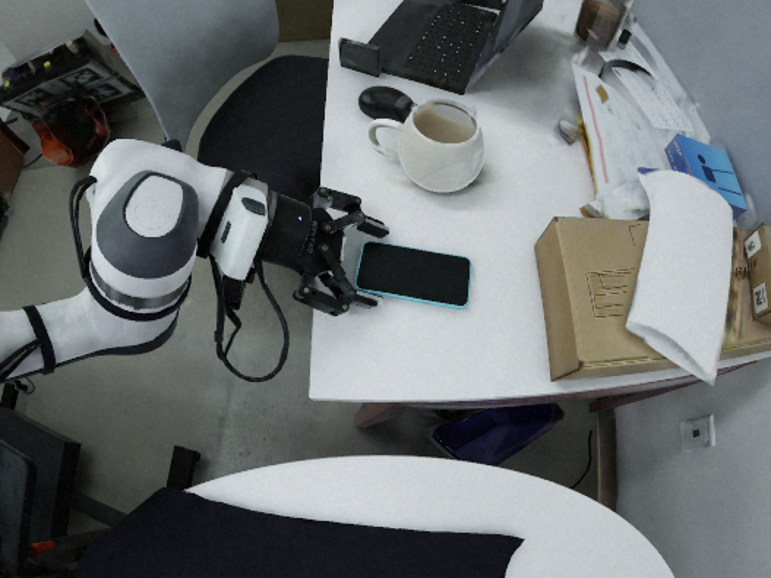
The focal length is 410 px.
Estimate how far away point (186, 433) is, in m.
1.115
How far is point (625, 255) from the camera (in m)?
0.409
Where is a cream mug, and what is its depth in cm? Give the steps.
Location: (452, 130)
Endpoints: (418, 103), (437, 191)
Size in pixels = sqrt((437 - 418)^2 + (191 - 103)^2) = 90 px
True size: about 11.8 cm
Distance from the camera = focal length * true size / size in pixels = 410 * 11.8 / 90 = 53.8 cm
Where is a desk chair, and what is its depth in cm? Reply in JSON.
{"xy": [204, 32], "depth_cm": 79.9}
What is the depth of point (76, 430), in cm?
112.0
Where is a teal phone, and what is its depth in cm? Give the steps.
Location: (432, 277)
Endpoints: (358, 265), (470, 284)
Size in pixels = sqrt((470 - 358)^2 + (284 - 265)^2) = 114 px
True size: about 14.1 cm
Distance from the camera = focal length * true size / size in pixels = 410 * 14.1 / 114 = 50.7 cm
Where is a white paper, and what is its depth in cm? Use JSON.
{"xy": [682, 291], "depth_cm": 35.9}
